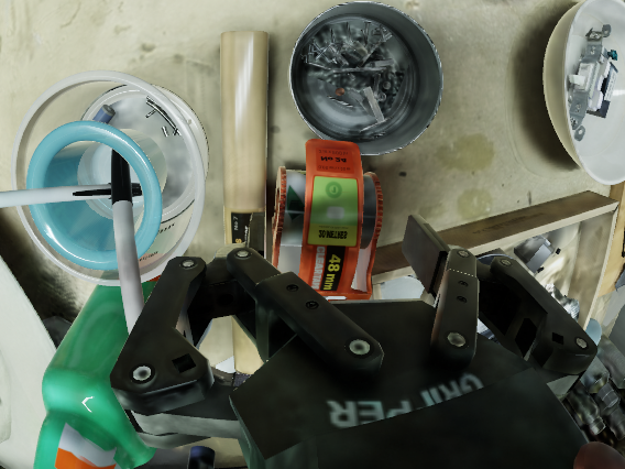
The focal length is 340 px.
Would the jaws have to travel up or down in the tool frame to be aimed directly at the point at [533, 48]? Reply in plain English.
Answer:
In the gripper's own frame, the vertical direction toward the point at [533, 48] is up.
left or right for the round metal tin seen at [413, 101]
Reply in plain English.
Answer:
Horizontally, the round metal tin seen at [413, 101] is offset from the gripper to the right.
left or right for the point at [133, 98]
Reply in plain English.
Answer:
Horizontally, the point at [133, 98] is offset from the gripper to the left.
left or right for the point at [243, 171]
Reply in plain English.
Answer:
Horizontally, the point at [243, 171] is offset from the gripper to the left.
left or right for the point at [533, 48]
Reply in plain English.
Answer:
Horizontally, the point at [533, 48] is offset from the gripper to the right.
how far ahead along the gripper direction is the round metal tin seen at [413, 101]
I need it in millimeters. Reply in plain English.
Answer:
To be level with the round metal tin seen at [413, 101], the gripper must still advance 59 mm.
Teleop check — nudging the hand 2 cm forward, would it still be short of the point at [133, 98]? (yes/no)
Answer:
Yes
